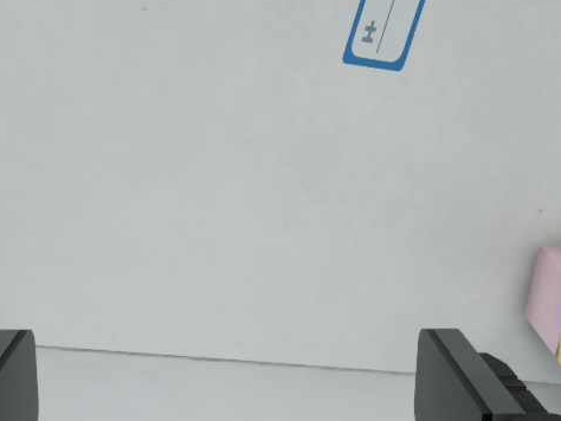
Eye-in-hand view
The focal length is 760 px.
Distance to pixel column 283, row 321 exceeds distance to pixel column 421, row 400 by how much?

19.3 cm

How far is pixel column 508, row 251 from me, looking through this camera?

33.6 cm

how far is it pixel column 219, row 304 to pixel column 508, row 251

12.9 cm

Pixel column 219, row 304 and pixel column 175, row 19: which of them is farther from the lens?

pixel column 219, row 304

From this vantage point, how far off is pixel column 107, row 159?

31.0 cm

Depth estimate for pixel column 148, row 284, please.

33.2 cm

